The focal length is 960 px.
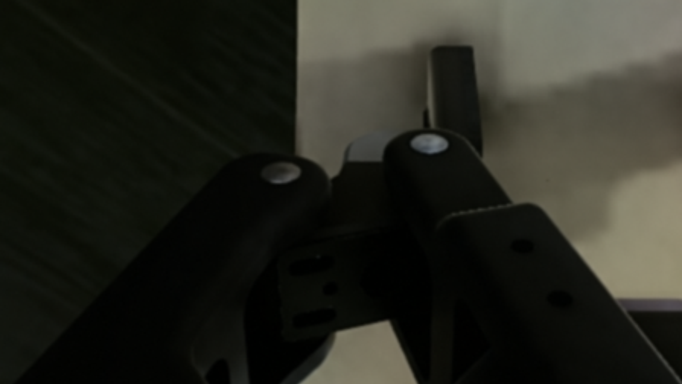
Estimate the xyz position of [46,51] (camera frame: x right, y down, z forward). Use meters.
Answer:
(-0.282, -0.138, 0.975)

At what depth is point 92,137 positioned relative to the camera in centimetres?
102.0

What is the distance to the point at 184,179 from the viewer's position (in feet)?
3.404

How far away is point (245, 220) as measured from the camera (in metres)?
0.111

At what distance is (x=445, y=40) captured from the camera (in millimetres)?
163

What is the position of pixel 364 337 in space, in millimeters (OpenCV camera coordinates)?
(5, 29, 199)

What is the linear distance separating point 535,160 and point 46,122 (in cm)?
90.6

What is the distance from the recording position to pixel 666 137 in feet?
0.557

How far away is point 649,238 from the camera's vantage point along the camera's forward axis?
0.181 metres

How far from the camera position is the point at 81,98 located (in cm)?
99.8

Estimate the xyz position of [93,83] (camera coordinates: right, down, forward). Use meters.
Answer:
(-0.241, -0.109, 0.989)

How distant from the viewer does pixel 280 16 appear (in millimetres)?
939

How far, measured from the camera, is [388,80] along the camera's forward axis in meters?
0.168
